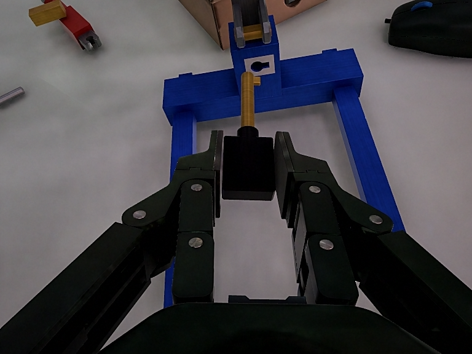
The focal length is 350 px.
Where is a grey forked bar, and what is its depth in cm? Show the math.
Location: (255, 21)
Edge pixels: (234, 24), (269, 21)
Apparent size = √((269 - 234)² + (24 - 21)²) = 35 px
Real size ≈ 2.0 cm
Depth = focal length × real size / apparent size = 350 × 2.0 / 35 = 20.0 cm
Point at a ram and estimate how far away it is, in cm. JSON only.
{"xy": [82, 36], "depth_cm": 39.0}
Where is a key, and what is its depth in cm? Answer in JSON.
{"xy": [247, 167], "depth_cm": 16.0}
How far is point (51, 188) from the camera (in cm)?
30.1
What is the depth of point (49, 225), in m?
0.281
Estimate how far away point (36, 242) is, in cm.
27.4
